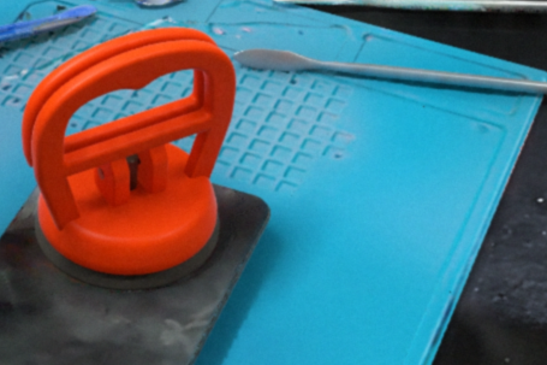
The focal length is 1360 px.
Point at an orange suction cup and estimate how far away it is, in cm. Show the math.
Pixel: (100, 198)
Endpoints: (128, 34), (128, 290)
Apparent span = 290 - 34 = 256 px
True span ≈ 7.6 cm
Distance = focal length * true span / apparent span = 1360 * 7.6 / 256 = 40.4 cm
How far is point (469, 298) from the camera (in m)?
0.432
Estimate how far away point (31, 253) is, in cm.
42.6
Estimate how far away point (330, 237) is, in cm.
44.7
